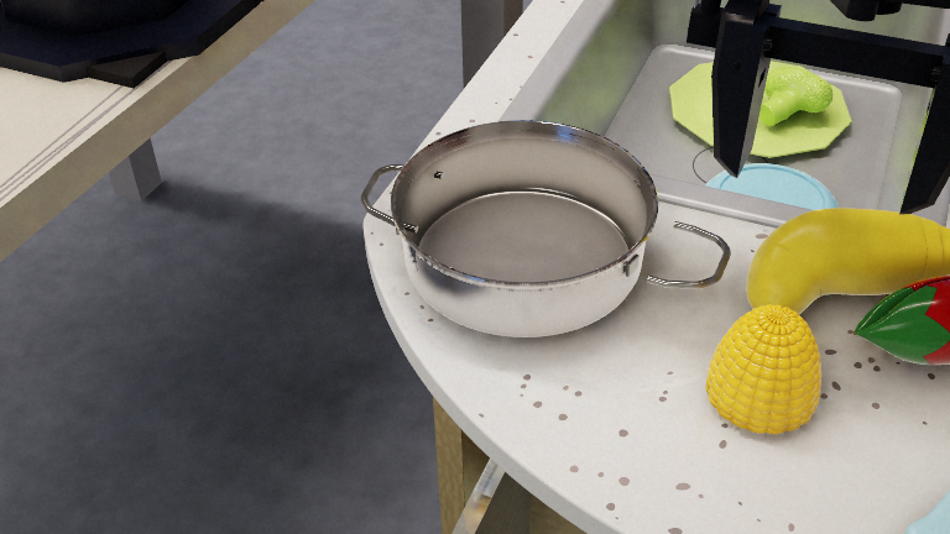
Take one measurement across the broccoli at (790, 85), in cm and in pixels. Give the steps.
Real span ≈ 2.6 cm
Edge pixels: (785, 67), (798, 109)
Span in the image = √((798 - 785)² + (109 - 67)²) = 44 px
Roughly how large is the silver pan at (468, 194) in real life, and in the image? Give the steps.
Real span ≈ 9.9 cm
Edge pixels: (412, 282), (642, 167)
Span in the image = √((642 - 412)² + (282 - 167)²) = 257 px
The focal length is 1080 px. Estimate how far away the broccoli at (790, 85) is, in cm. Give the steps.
Depth = focal length · real span / span in the image = 1080 · 2.6 / 44 = 63.8 cm
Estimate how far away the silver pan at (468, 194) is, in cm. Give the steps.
Depth = focal length · real span / span in the image = 1080 · 9.9 / 257 = 41.6 cm
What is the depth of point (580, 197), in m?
0.445
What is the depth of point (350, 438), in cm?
101.3
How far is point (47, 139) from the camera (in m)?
0.471
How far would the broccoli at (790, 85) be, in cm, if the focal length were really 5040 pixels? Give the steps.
Depth = focal length · real span / span in the image = 5040 · 2.6 / 44 = 297.8 cm
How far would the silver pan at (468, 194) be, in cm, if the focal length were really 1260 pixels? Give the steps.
Depth = focal length · real span / span in the image = 1260 · 9.9 / 257 = 48.5 cm
